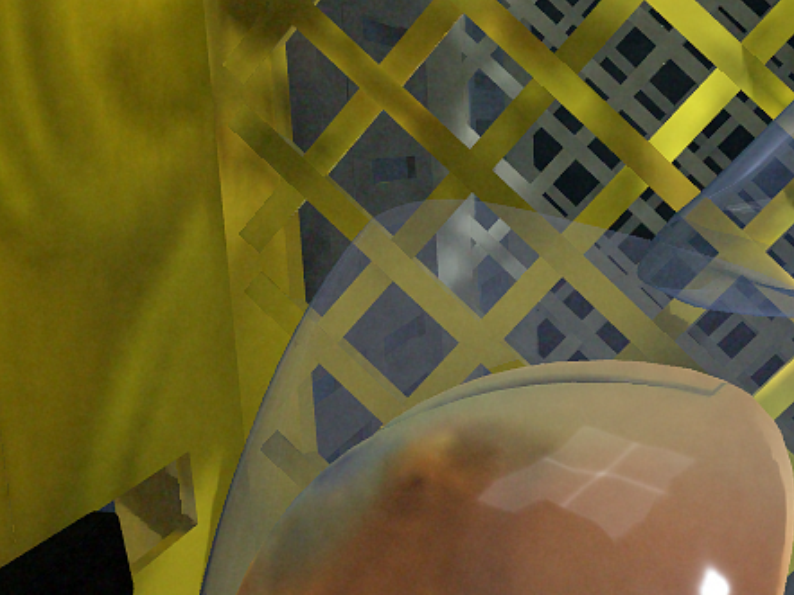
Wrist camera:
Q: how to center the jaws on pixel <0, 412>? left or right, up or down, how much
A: 6 cm left; 2 cm up
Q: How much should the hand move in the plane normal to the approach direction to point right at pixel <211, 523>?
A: 5 cm left; 3 cm down
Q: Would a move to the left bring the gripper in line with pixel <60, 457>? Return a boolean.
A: true
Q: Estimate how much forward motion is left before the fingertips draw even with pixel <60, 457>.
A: 1 cm
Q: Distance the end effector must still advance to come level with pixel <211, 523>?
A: 4 cm
